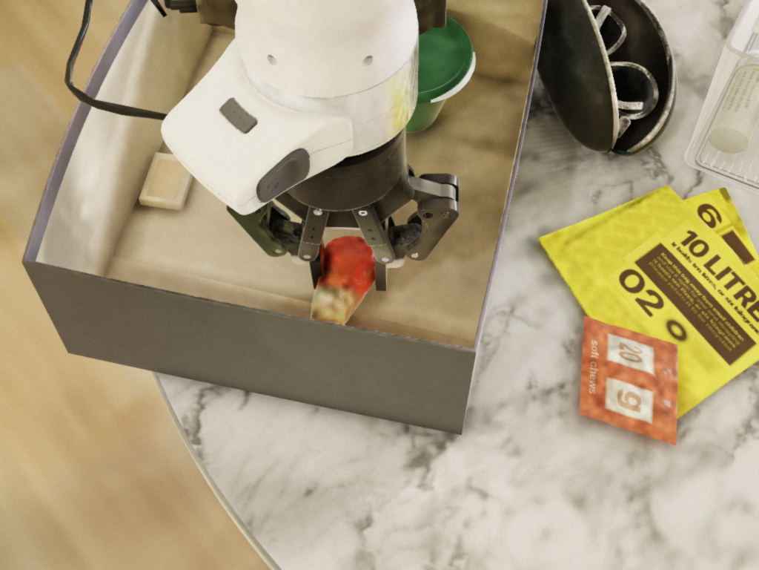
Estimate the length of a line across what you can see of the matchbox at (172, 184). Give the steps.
Physical span ≈ 3.3 cm
Edges: (146, 176), (188, 189)
Apparent span = √((188 − 146)² + (189 − 176)²) = 44 px
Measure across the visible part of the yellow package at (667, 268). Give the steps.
Physical span ≈ 14.8 cm
Edges: (625, 203), (736, 376)
Apparent span = √((736 − 625)² + (376 − 203)²) = 206 px
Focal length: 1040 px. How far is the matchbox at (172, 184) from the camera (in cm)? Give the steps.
Depth = focal length × physical span / apparent span = 1040 × 3.3 / 44 = 78.0 cm
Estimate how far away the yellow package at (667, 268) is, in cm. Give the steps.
Depth = focal length × physical span / apparent span = 1040 × 14.8 / 206 = 74.7 cm
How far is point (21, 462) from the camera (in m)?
1.421
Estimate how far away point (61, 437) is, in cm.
144.0
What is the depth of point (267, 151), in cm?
48.6
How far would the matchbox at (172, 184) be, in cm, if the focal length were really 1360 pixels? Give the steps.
Depth = focal length × physical span / apparent span = 1360 × 3.3 / 44 = 102.0 cm
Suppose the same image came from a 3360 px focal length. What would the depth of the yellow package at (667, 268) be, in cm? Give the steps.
Depth = focal length × physical span / apparent span = 3360 × 14.8 / 206 = 241.4 cm
